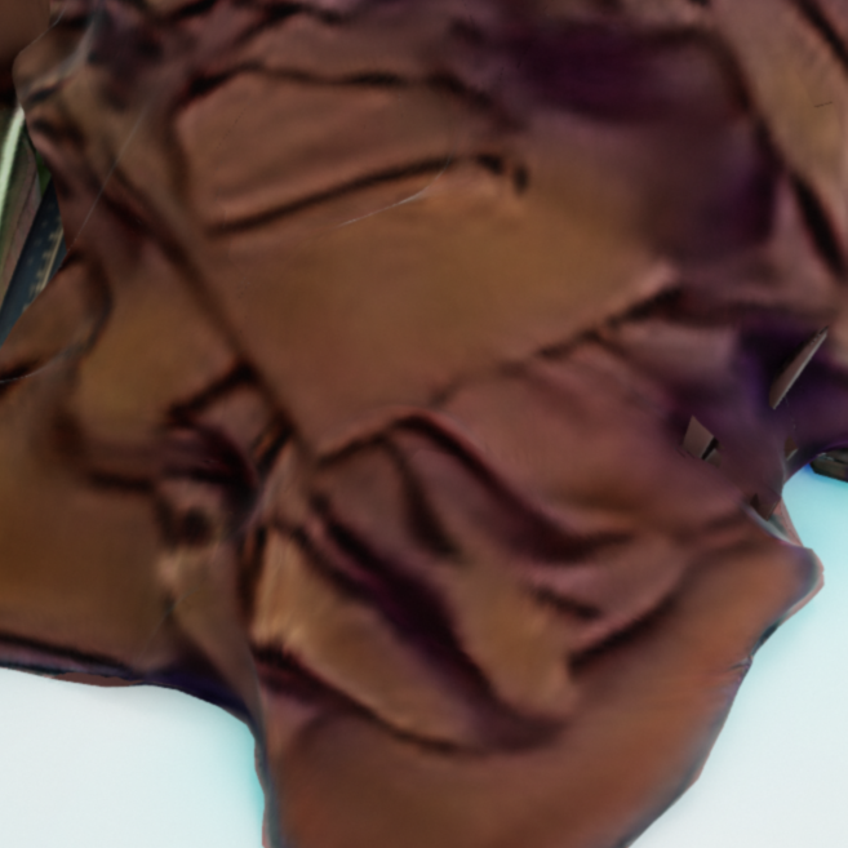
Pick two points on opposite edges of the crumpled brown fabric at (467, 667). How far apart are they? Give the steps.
True span ≈ 11.8 cm
Opposite edges: (196, 697), (771, 635)
Span in pixels = √((771 − 196)² + (697 − 635)²) = 578 px
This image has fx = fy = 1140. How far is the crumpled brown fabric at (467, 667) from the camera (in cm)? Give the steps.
Depth = focal length × true span ÷ span in pixels = 1140 × 11.8 ÷ 578 = 23.3 cm
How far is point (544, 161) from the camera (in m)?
0.26
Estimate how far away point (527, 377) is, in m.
0.24
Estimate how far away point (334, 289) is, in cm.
25.8
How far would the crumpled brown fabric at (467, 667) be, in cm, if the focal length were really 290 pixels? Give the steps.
Depth = focal length × true span ÷ span in pixels = 290 × 11.8 ÷ 578 = 5.9 cm
